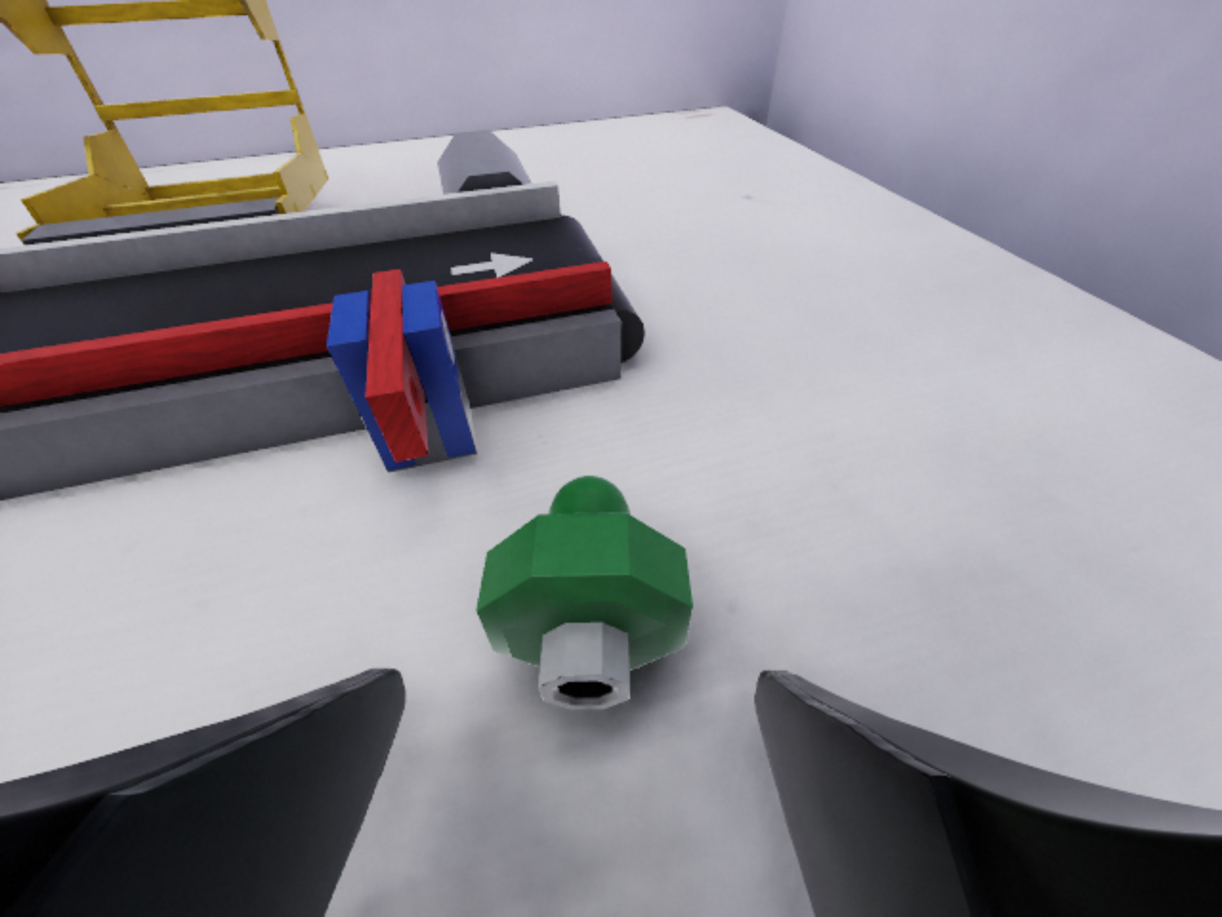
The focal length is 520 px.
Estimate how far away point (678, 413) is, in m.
0.221
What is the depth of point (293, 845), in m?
0.077
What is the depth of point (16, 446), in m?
0.182
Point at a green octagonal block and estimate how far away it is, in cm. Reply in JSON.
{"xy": [598, 595], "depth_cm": 11.1}
